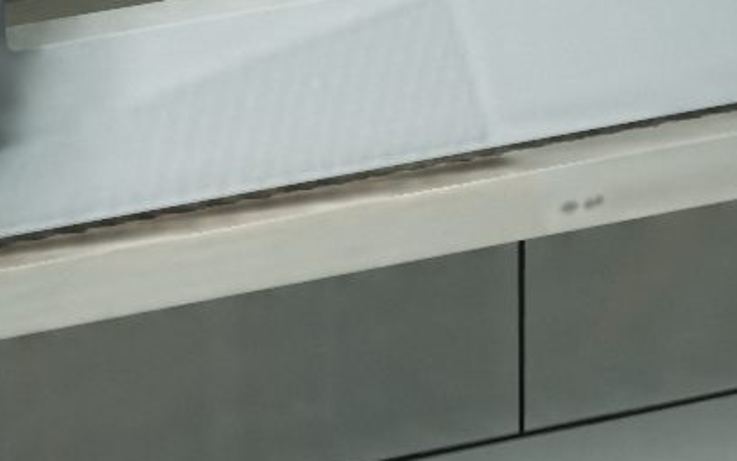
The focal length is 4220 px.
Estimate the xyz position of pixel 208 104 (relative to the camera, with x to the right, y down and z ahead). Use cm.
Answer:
(-1.9, -1.5, 51.2)

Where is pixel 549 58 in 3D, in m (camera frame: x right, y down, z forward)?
(0.023, -0.022, 0.533)

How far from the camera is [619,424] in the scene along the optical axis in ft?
2.197

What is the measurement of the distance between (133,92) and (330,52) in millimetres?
27

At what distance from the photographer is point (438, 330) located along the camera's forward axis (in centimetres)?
64.9

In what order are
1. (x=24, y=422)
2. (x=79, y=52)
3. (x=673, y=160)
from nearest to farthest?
(x=79, y=52)
(x=673, y=160)
(x=24, y=422)

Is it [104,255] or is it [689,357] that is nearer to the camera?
[104,255]

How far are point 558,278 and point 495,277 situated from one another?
11mm

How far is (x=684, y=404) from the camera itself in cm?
67.4

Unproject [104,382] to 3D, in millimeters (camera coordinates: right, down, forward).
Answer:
(-39, 23, 624)

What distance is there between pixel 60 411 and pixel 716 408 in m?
0.115

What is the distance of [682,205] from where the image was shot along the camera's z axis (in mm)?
541

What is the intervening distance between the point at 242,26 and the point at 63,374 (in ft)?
0.402

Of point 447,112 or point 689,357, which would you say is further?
point 689,357

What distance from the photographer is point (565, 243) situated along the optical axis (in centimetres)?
65.5

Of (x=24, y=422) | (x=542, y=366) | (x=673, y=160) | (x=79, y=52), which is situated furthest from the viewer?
(x=542, y=366)

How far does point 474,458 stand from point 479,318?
0.076 ft

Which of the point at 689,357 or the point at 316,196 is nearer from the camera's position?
the point at 316,196

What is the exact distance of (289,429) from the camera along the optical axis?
64.2cm

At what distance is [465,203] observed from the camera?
526 millimetres

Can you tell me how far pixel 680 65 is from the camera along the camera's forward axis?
543 millimetres

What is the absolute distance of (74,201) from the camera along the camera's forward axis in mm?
507

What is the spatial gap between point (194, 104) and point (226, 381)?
12.8cm
